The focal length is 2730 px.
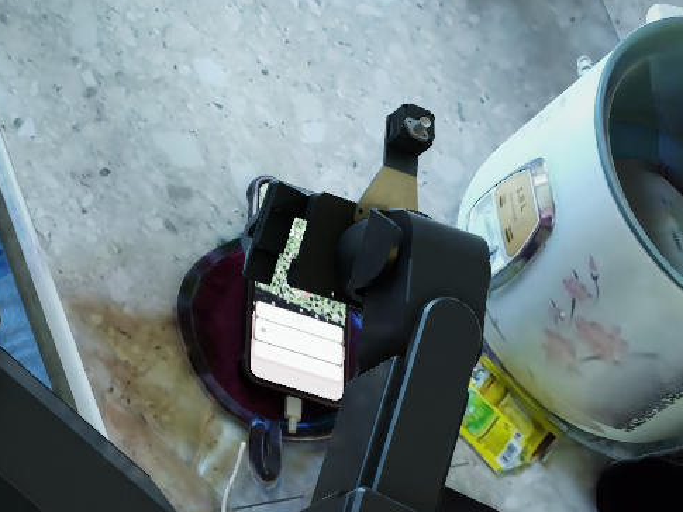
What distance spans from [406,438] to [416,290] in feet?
0.337

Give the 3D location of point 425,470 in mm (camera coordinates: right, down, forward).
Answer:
(50, 128, 1629)

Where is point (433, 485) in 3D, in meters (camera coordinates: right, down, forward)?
(0.055, 0.137, 1.628)

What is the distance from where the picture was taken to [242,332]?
6.080 ft

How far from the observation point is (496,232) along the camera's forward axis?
1.917m

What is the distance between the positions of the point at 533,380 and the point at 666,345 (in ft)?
0.391

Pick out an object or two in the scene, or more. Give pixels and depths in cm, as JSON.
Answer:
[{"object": "white rice cooker pot", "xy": [583, 286], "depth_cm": 186.9}]

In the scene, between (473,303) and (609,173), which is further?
(609,173)

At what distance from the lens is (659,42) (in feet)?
6.332

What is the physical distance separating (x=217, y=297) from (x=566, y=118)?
0.892 ft

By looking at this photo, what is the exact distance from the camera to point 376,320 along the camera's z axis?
5.593 ft

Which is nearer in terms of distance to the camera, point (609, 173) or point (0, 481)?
point (0, 481)

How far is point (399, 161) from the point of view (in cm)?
180.7

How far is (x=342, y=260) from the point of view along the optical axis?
177.8 cm

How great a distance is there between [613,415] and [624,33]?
399mm

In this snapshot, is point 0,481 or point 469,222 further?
point 469,222

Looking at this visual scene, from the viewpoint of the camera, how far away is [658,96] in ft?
6.599

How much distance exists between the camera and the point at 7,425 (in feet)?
4.917
